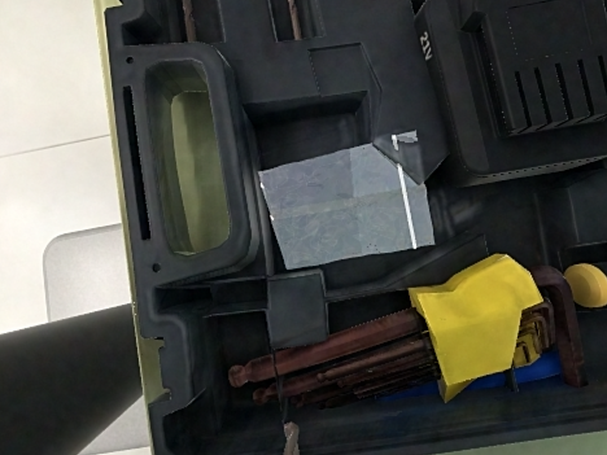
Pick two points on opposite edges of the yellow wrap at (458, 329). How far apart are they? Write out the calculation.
Real size ≈ 13.2 cm
Endpoints: (281, 350), (577, 316)
Size in the image = √((577 − 281)² + (350 − 316)²) = 298 px
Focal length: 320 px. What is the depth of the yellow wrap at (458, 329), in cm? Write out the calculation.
Depth = focal length × real size / size in the image = 320 × 13.2 / 298 = 14.2 cm
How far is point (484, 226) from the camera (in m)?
0.172
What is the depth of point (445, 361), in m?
0.139
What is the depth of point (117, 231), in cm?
70.5
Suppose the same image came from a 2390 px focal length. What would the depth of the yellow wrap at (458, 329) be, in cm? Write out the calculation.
Depth = focal length × real size / size in the image = 2390 × 13.2 / 298 = 105.9 cm
